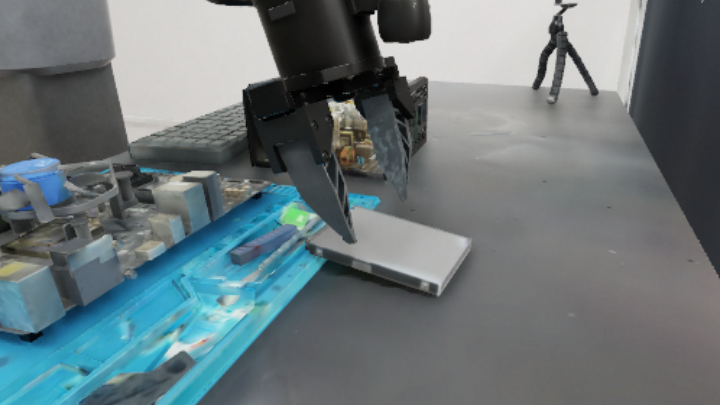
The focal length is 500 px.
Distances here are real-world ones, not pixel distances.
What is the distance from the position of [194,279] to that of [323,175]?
0.111m

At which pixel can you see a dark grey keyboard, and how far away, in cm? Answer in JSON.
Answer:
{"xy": [216, 136], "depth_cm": 59.6}

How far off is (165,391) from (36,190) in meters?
0.158

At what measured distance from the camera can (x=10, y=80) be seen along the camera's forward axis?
23.49 inches

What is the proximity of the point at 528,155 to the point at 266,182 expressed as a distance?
0.304 m

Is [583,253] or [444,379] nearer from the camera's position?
[444,379]

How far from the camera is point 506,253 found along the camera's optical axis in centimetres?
35.7

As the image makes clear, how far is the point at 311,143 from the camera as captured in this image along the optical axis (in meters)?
0.275

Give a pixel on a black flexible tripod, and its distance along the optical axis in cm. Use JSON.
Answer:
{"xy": [561, 35], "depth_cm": 82.8}

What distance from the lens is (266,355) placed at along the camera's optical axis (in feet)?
0.895

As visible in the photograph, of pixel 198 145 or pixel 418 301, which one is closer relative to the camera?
pixel 418 301

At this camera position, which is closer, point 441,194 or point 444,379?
point 444,379

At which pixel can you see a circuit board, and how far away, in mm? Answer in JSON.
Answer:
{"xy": [23, 256], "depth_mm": 365}

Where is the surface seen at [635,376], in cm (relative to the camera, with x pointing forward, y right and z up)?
(23.6, 13.9, -8.8)

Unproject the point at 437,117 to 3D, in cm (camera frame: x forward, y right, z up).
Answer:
(75.4, 12.1, 13.0)

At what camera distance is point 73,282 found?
29.3 cm

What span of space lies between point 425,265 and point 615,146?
402 mm

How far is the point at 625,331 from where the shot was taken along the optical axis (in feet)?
0.877

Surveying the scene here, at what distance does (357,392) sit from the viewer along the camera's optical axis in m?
0.242

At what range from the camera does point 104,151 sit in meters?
0.692
